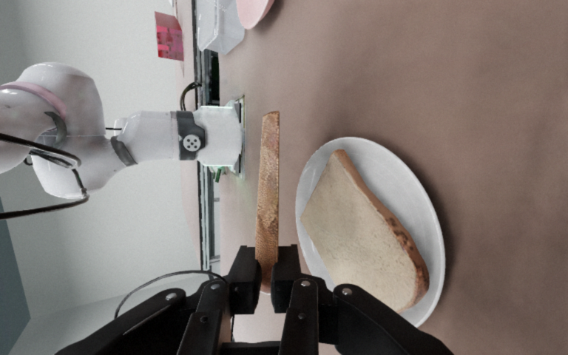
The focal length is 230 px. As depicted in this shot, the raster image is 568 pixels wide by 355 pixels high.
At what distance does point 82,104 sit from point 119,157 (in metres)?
0.107

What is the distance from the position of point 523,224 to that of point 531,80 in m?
0.079

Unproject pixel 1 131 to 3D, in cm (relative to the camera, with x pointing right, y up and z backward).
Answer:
(-38.1, 6.2, -30.4)

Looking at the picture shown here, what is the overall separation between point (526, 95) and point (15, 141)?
305 millimetres

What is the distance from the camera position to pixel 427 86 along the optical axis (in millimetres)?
168

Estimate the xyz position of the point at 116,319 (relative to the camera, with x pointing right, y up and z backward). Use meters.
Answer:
(-0.066, -0.056, -0.089)

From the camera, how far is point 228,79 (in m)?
0.623

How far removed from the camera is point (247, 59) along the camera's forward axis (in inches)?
19.15

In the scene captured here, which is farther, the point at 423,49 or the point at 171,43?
the point at 171,43

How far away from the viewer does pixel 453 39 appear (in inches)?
5.97

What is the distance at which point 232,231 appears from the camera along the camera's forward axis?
2.251 feet

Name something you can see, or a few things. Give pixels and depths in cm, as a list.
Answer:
- bread slice (269, 163): 17.1 cm
- clear plastic container (204, 6): 51.7 cm

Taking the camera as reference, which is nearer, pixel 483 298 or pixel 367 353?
pixel 367 353

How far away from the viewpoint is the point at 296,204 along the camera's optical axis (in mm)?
306

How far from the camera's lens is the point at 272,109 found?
1.298ft

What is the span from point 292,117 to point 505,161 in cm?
25.1

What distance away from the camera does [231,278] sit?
0.123m

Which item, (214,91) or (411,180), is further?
(214,91)
